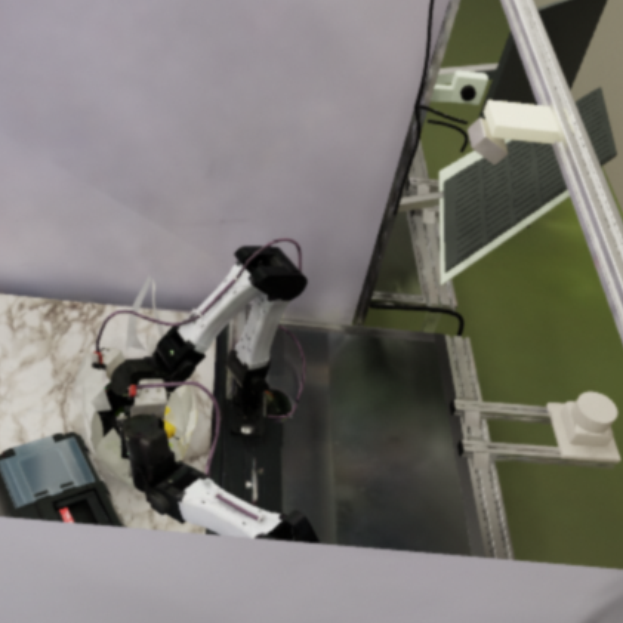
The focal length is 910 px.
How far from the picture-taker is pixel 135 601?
80.4 centimetres

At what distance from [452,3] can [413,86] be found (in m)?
0.170

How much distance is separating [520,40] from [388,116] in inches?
24.19

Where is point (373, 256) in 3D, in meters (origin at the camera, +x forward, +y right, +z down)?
(2.155, 0.139, -0.123)

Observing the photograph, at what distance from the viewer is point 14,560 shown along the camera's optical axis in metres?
0.748

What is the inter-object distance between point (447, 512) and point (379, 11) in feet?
3.274

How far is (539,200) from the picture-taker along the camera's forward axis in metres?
2.189

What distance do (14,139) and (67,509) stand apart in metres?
0.805

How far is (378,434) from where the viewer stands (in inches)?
79.88

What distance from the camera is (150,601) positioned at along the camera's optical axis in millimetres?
804

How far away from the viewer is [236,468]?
1895 mm

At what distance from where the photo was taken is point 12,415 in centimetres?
188.3

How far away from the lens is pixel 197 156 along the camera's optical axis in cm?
193.1

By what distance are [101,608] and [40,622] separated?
0.226 ft

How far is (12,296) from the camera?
2126mm

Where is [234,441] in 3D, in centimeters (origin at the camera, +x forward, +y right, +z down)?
(194.4, -16.8, 28.2)

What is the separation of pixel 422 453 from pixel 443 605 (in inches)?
47.37

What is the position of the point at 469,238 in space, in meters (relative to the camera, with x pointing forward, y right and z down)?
(2.041, 0.339, -0.154)
